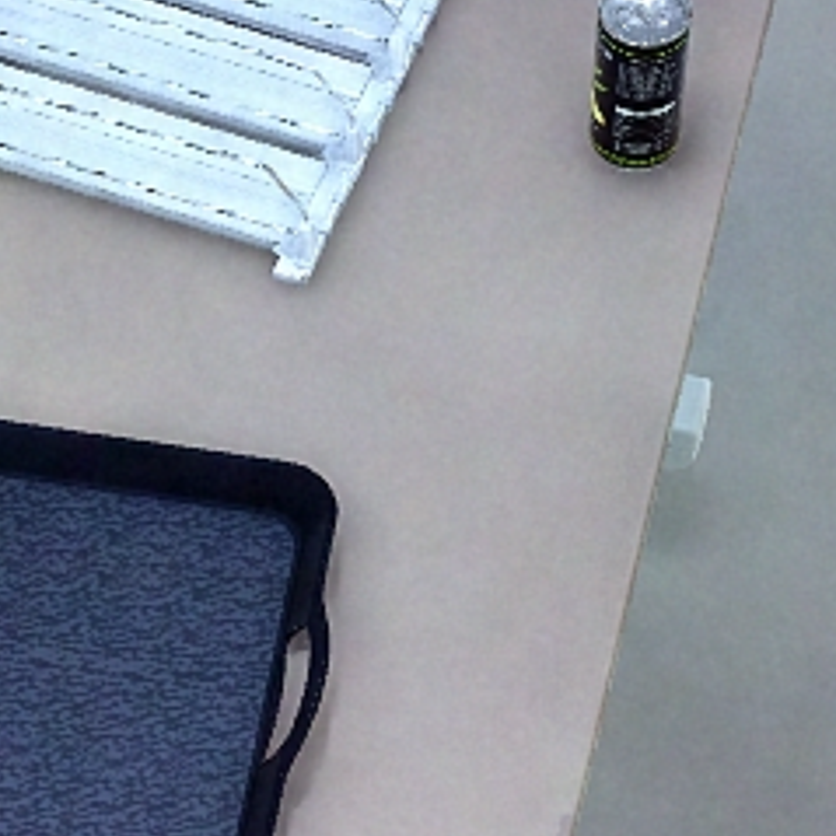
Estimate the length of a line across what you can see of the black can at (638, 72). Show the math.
Real span ~ 5.1 cm
Opposite edges: (594, 69), (685, 76)
Apparent span = sqrt((685 - 594)**2 + (76 - 69)**2) = 91 px
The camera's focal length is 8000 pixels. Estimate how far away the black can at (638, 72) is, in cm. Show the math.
Depth = focal length * real span / apparent span = 8000 * 5.1 / 91 = 448.4 cm
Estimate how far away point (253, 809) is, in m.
4.236
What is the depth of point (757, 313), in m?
5.606
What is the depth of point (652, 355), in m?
4.438
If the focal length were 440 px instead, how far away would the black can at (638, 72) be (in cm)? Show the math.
Depth = focal length * real span / apparent span = 440 * 5.1 / 91 = 24.7 cm
